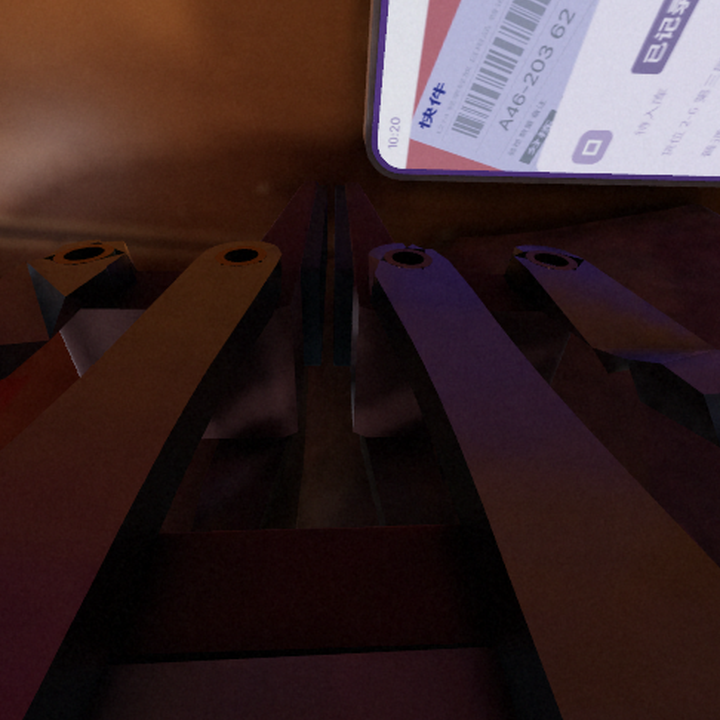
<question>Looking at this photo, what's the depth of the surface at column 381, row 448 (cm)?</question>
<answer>5.5 centimetres, roughly.</answer>
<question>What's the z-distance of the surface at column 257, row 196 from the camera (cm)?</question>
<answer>Its depth is about 10.6 centimetres.</answer>
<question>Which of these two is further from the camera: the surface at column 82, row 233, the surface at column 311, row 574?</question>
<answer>That's the surface at column 82, row 233.</answer>
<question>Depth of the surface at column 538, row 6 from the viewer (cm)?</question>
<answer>That's 6.2 centimetres.</answer>
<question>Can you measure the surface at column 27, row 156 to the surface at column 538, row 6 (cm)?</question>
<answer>Straight line: 14.8 centimetres.</answer>
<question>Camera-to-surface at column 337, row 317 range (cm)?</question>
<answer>5.6 centimetres.</answer>
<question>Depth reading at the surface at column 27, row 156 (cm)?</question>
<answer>Roughly 9.1 centimetres.</answer>
